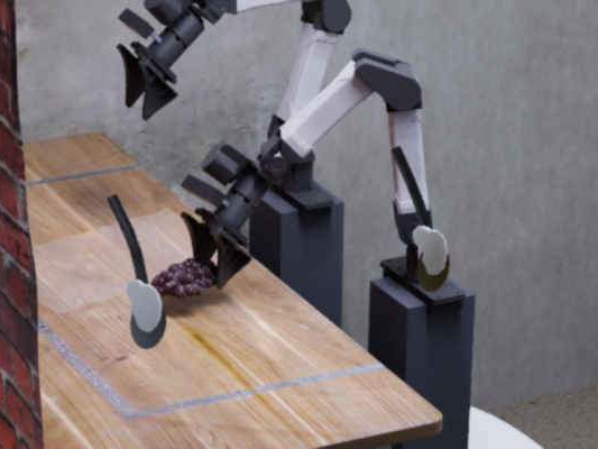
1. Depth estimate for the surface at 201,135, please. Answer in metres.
~5.25 m.
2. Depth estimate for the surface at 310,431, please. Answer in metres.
~3.84 m.
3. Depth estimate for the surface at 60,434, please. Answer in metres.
~3.82 m.
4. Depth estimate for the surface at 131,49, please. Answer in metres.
~5.11 m.
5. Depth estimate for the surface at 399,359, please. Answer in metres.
~4.35 m.
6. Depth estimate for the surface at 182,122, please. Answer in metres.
~5.22 m.
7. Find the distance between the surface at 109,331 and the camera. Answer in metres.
~4.18 m.
